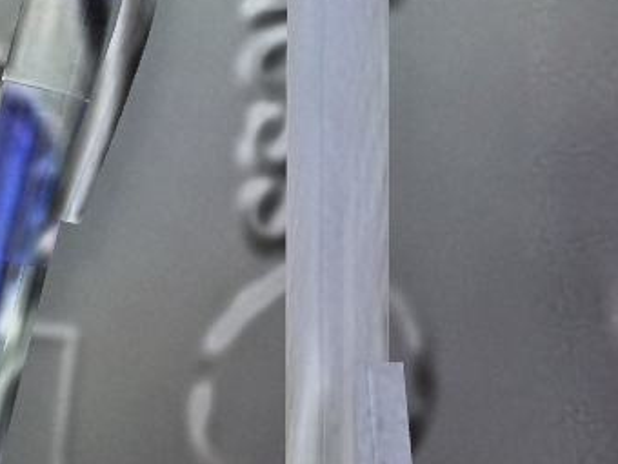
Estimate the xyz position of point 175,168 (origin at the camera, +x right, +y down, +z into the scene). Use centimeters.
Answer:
(-1.6, -0.8, 18.4)

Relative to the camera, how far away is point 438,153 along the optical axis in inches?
6.89

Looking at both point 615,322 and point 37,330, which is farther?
point 37,330

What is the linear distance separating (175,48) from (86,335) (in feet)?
0.117

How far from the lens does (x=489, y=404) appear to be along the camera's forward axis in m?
0.172

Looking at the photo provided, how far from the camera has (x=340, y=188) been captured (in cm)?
14.7

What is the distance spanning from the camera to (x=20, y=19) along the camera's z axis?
180 millimetres

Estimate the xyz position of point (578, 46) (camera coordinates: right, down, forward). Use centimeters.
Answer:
(3.0, -2.1, 17.1)

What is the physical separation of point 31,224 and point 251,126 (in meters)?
0.028

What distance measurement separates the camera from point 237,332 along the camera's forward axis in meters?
0.181

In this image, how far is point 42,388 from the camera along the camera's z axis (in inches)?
7.38

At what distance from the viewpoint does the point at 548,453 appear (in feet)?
0.555

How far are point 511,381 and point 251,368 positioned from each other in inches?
1.19

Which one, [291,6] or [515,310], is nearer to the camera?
[291,6]

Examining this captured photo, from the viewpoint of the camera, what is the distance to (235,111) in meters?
0.183

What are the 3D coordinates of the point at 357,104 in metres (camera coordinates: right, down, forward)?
(0.005, -0.012, 0.147)

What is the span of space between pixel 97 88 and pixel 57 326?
30 millimetres

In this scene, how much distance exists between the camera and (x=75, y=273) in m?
0.187

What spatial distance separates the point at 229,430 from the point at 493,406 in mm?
31
